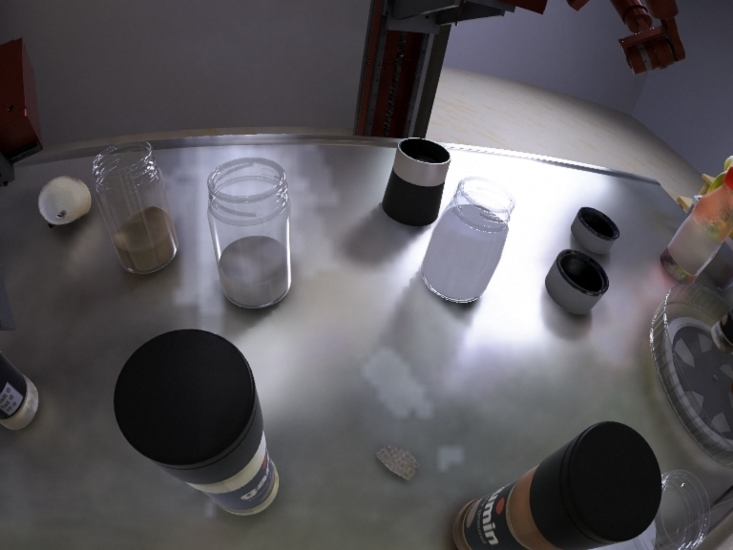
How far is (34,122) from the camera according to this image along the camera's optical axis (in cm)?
15.9

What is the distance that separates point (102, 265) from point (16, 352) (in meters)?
0.10

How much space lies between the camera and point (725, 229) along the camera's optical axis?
0.28m

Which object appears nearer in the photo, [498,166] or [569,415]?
[569,415]

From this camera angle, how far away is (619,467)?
0.09 metres

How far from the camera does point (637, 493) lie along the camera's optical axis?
82mm

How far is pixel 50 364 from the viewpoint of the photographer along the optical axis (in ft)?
0.62

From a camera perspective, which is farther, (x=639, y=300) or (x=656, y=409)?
(x=639, y=300)

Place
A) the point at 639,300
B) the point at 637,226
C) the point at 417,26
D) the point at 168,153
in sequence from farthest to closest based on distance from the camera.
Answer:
the point at 417,26, the point at 637,226, the point at 168,153, the point at 639,300

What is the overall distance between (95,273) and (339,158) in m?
0.28

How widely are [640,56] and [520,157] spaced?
0.39 m

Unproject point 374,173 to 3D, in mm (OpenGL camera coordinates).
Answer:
(9, 108, -392)

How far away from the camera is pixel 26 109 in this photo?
141 millimetres

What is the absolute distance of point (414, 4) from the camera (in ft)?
2.00

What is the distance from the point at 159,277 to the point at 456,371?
0.23 meters

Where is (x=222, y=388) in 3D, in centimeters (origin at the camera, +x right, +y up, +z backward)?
(-3.8, -3.0, -9.2)

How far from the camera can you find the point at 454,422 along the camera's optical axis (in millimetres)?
213
